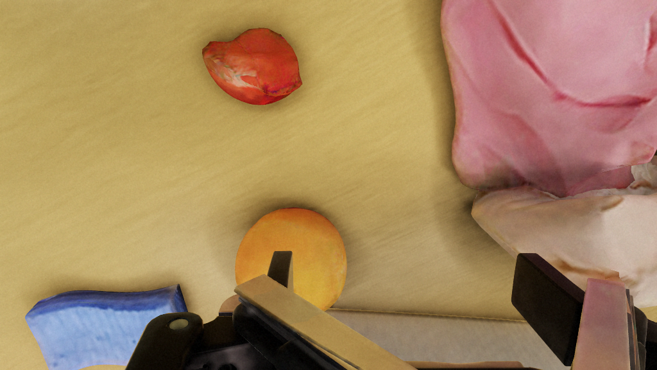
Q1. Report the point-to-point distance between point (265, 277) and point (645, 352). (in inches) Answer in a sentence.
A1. From point (265, 277) to point (645, 352) it is 3.5 inches.

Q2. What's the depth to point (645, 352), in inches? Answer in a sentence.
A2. The camera is separated from point (645, 352) by 3.5 inches.

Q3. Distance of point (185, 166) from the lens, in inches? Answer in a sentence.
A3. As far as I can tell, point (185, 166) is 11.4 inches from the camera.

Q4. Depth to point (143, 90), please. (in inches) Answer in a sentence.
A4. The estimated depth of point (143, 90) from the camera is 10.5 inches.

